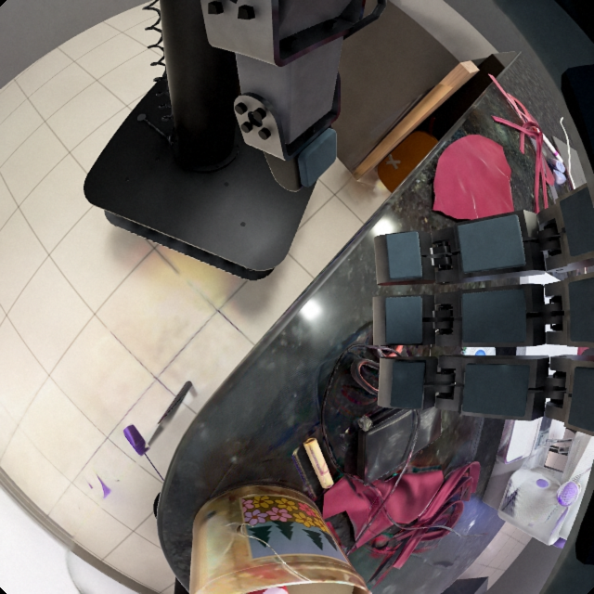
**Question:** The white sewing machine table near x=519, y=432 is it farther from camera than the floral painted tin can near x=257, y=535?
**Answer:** yes

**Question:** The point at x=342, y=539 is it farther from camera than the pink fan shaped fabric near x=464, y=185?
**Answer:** no

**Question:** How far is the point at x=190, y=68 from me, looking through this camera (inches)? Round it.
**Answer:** 14 inches

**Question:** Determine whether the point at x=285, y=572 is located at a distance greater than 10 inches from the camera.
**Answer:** no

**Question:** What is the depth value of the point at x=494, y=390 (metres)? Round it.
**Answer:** 0.10 metres

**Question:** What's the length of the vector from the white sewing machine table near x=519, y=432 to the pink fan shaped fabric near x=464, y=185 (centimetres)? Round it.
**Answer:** 36 centimetres

